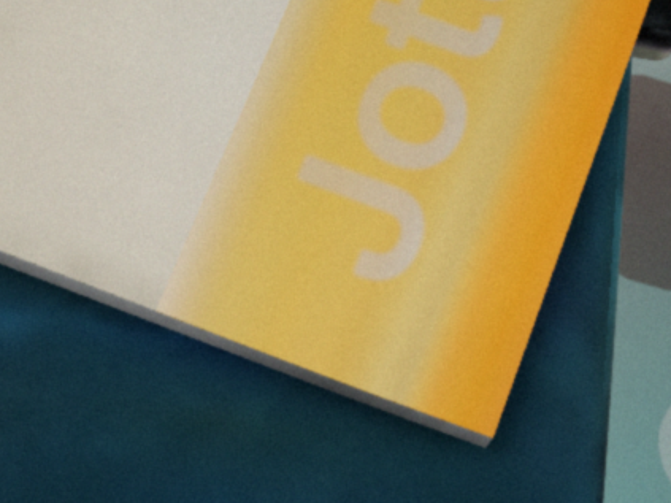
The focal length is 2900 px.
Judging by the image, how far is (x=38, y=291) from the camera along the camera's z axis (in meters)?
0.426

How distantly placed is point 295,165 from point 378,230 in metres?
0.016

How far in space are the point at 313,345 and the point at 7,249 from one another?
4.6cm

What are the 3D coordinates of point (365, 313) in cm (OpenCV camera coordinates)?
(0.4, 0.9, 42.3)

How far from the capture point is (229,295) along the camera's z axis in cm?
42.1

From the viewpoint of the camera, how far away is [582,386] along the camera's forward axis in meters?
0.431

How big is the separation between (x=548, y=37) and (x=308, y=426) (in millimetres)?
70

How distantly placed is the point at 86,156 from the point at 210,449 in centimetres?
4.7

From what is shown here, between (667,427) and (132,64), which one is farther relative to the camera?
(667,427)

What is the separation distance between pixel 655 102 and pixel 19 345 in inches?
18.32

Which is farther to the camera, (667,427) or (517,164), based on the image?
(667,427)

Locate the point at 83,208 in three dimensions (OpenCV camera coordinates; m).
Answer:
(-0.037, -0.006, 0.422)

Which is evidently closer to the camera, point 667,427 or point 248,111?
point 248,111

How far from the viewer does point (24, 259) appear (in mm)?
419

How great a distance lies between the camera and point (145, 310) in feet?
1.381

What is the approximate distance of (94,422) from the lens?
0.421 metres

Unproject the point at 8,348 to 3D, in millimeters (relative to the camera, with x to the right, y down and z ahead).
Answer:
(-48, 14, 423)

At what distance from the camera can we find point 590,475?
42.8 centimetres

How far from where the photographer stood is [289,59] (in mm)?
433

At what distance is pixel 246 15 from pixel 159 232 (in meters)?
0.037

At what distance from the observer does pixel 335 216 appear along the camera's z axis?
1.399 feet
